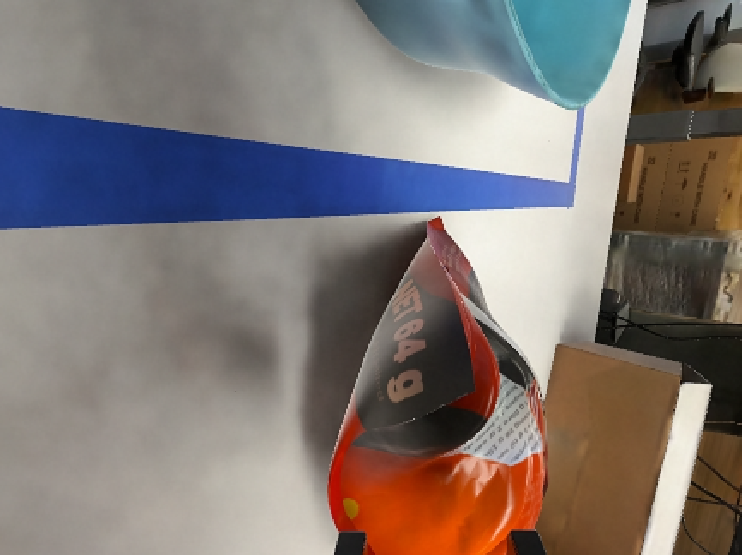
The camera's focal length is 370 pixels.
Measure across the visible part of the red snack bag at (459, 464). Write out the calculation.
True size: about 7.8 cm
Edges: (341, 425), (544, 492)
Size in pixels = sqrt((544 - 341)^2 + (492 - 425)^2) = 214 px
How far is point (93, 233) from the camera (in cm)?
8.6
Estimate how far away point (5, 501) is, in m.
0.08
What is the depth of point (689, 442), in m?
0.35
